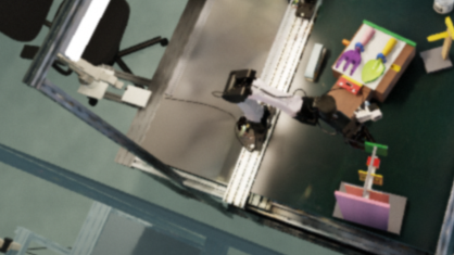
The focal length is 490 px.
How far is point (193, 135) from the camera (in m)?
2.04
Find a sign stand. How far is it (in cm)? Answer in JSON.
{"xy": [440, 59], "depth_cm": 186.9}
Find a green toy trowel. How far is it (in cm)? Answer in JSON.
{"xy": [374, 72], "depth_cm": 184.3}
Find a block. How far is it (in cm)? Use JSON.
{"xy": [391, 77], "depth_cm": 182.3}
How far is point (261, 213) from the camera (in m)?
1.90
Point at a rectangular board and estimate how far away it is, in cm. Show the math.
Position in the image: (370, 43)
Edges: (353, 79), (384, 33)
Size in pixels = sqrt((384 - 353)**2 + (79 - 33)**2) = 55 px
Actual size ~ 22.0 cm
Depth = focal length * actual size / size in pixels = 490 * 22.0 / 55 = 196.0 cm
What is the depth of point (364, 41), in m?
1.88
